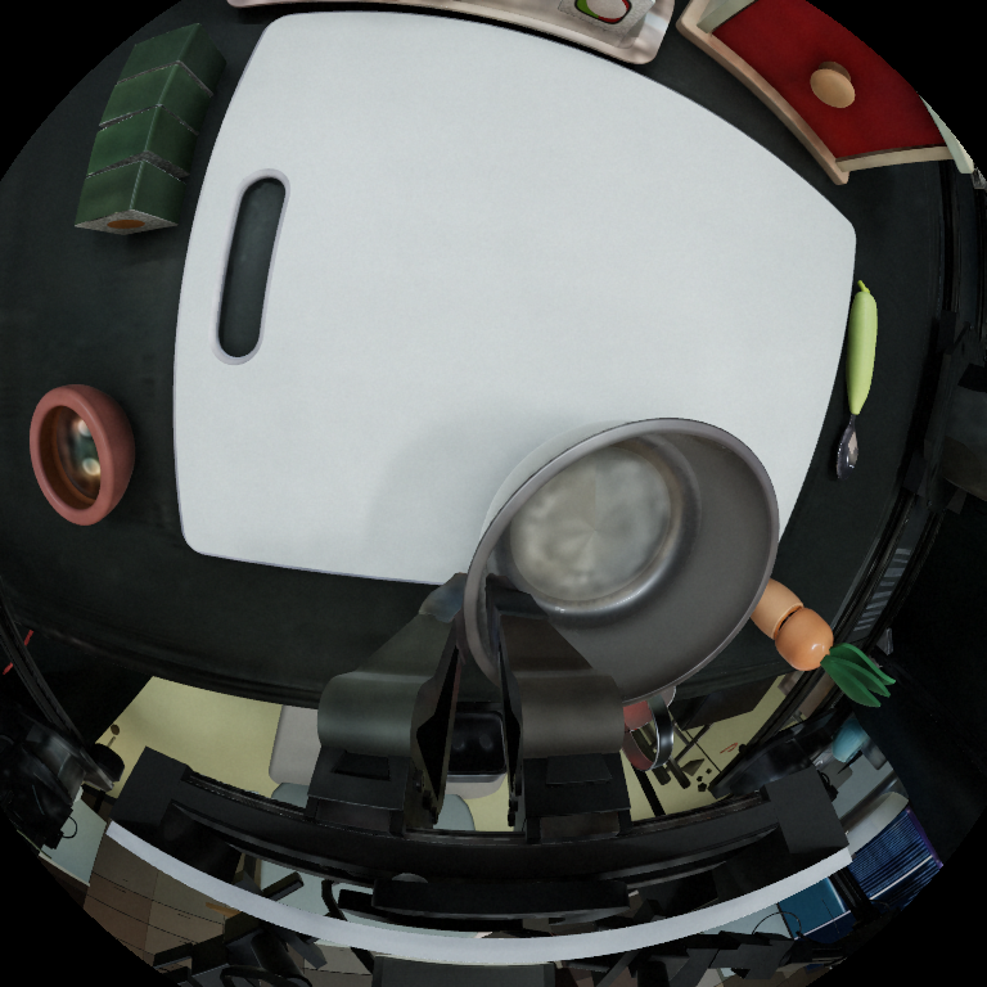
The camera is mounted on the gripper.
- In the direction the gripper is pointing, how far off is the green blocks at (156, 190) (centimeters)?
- 0.8 cm
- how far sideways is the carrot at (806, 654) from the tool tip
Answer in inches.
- right by 8.2 in
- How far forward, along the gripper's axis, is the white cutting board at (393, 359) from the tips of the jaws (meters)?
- 0.041 m
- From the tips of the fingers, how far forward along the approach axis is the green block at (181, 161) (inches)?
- 0.9 in
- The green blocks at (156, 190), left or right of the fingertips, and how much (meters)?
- left by 0.128 m
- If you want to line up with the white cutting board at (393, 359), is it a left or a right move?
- left
